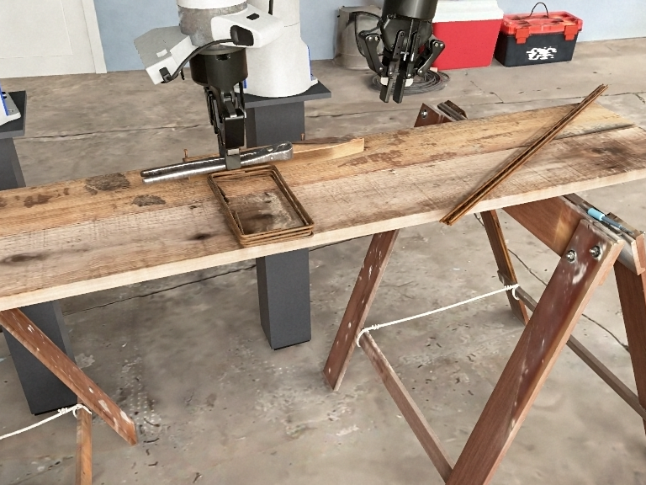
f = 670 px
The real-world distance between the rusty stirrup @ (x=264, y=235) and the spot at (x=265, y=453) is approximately 81 centimetres.
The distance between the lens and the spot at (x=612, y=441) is 153 centimetres.
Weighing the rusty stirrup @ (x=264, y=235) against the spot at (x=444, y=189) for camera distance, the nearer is the rusty stirrup @ (x=264, y=235).
